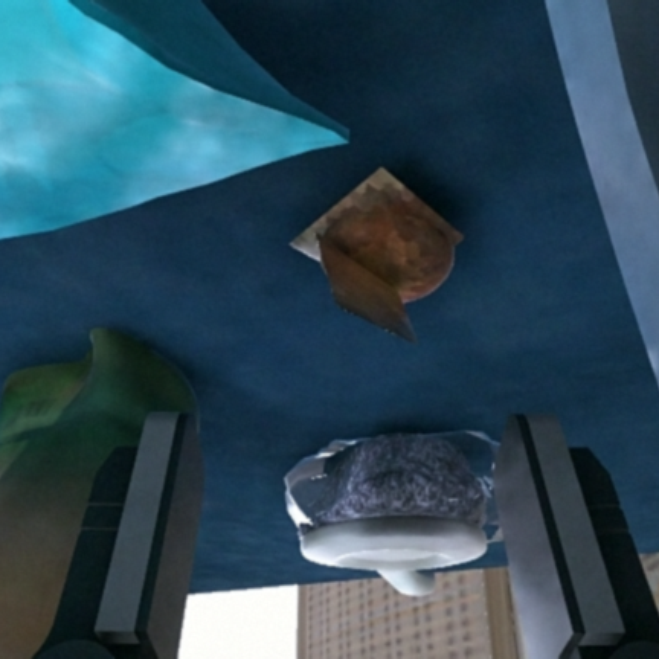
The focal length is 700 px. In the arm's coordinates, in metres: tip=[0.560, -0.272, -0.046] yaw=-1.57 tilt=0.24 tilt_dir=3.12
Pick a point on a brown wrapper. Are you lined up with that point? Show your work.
Brown wrapper: pixel (366, 276)
Where the gripper would land: (347, 272)
Gap right in the picture ≈ 0.004 m
Gap up in the picture ≈ -0.001 m
Picture right, in the arm's axes = (cos(yaw), sin(yaw)) = (cos(-1.57), sin(-1.57)) = (0.001, -1.000)
Picture up, in the arm's axes = (-sin(yaw), cos(yaw)) = (1.000, 0.001)
Move = gap right · picture right + gap up · picture up = 0.004 · (0.001, -1.000) + (-0.001) · (1.000, 0.001) = (-0.001, -0.004) m
Target = tip + move = (0.560, -0.272) + (-0.001, -0.004) = (0.559, -0.276) m
Length of the move = √((-0.001)² + (-0.004)²) = 0.004 m
Lined up (within 0.02 m)? 0.004 < 0.02, so yes
